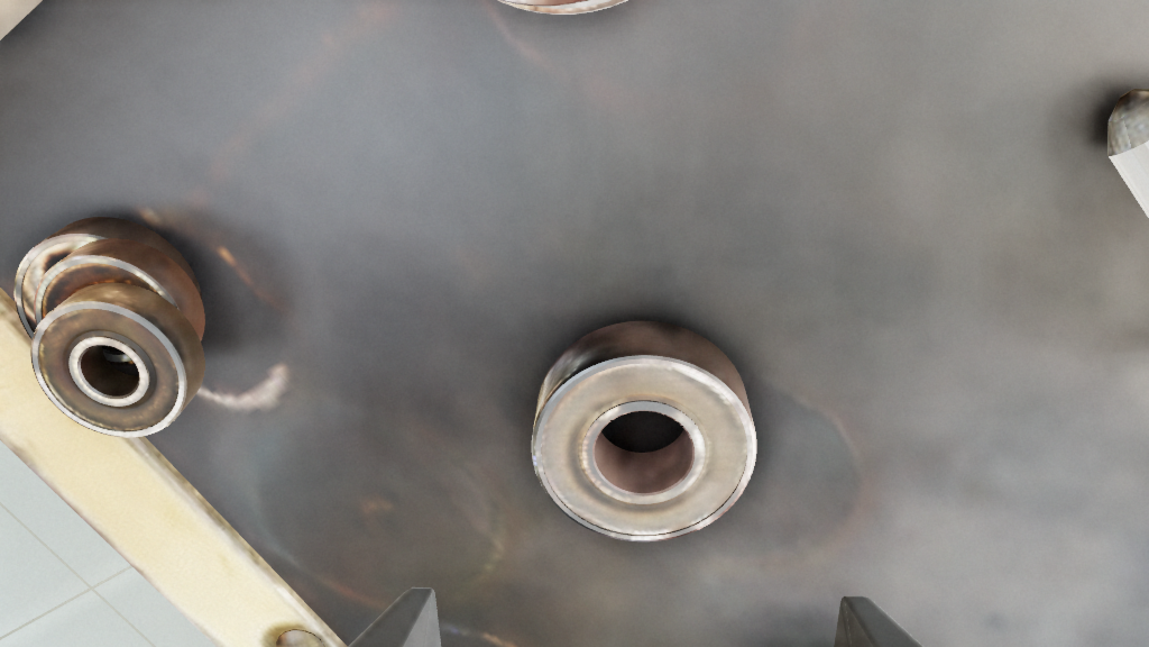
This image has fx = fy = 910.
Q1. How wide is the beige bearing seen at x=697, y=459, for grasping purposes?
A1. 3.3 centimetres

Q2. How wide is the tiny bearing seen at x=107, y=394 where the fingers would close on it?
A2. 2.1 centimetres

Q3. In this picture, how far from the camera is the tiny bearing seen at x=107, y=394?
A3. 12.9 centimetres

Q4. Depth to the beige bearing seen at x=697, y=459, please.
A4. 14.0 centimetres

